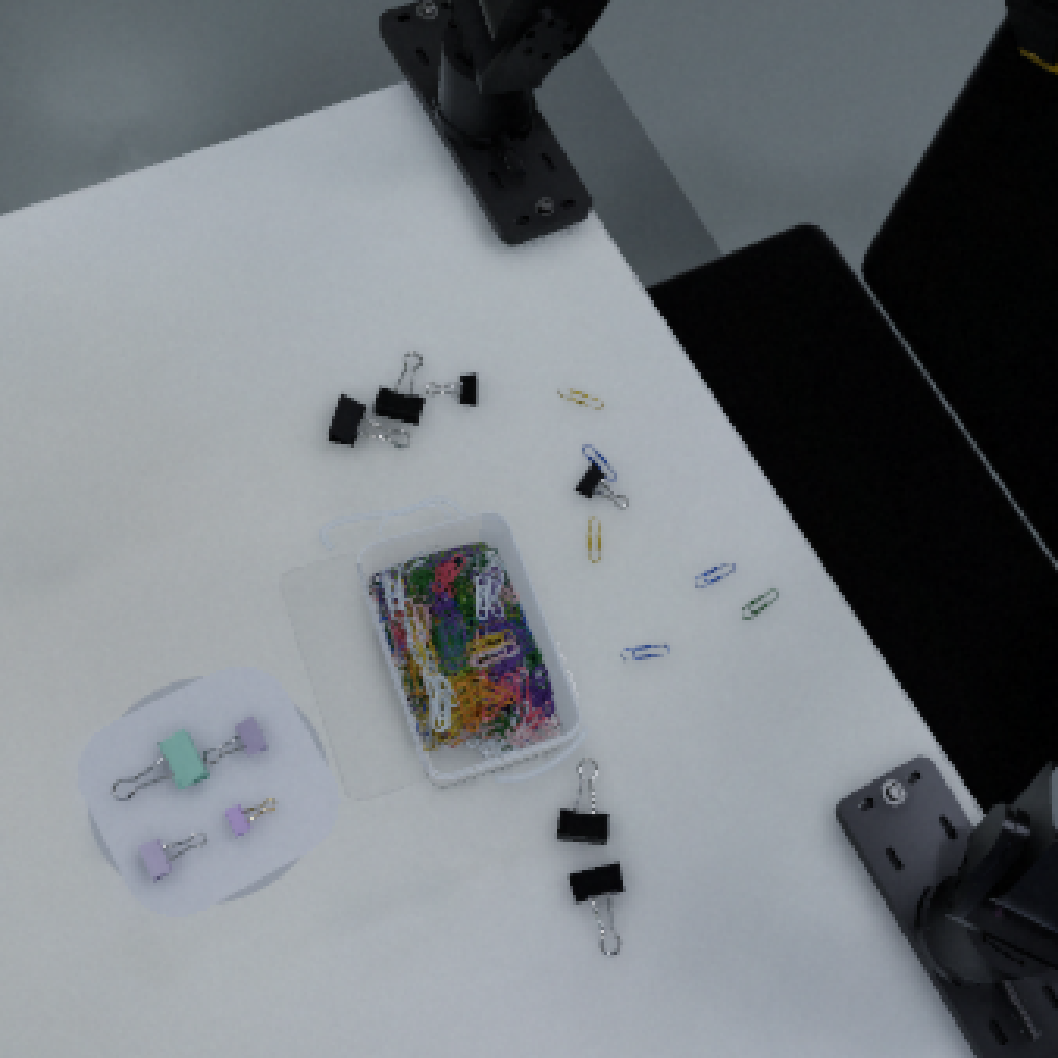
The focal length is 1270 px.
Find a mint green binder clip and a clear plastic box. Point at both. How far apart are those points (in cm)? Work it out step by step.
Mint green binder clip: pixel (195, 768), depth ≈ 69.0 cm
Clear plastic box: pixel (380, 734), depth ≈ 68.1 cm
Offset in the image plane ≈ 10.4 cm
Depth offset = 69.0 - 68.1 = 0.9 cm
Straight-line distance = √(offset in the image plane² + depth offset²) = √(10.4² + 0.9²) = 10.4 cm
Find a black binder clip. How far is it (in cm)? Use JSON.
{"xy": [590, 824], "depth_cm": 72.1}
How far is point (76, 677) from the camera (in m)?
0.71
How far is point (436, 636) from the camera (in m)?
0.72
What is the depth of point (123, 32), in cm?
176.0
